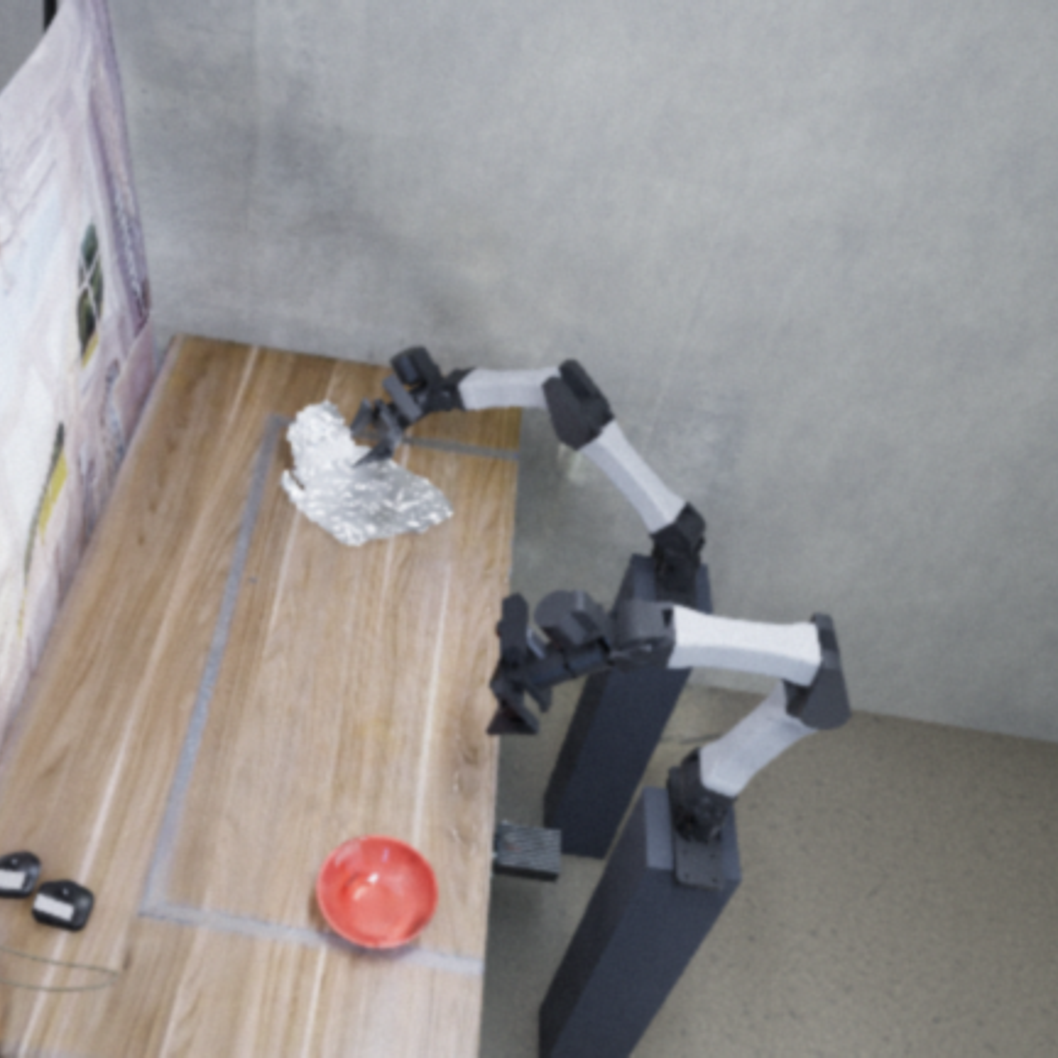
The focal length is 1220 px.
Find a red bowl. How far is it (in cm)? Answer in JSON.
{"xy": [390, 887], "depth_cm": 171.7}
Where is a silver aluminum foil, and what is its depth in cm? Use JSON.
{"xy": [390, 505], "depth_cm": 224.5}
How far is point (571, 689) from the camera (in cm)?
306.9
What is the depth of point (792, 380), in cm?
245.0
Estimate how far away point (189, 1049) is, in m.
1.54
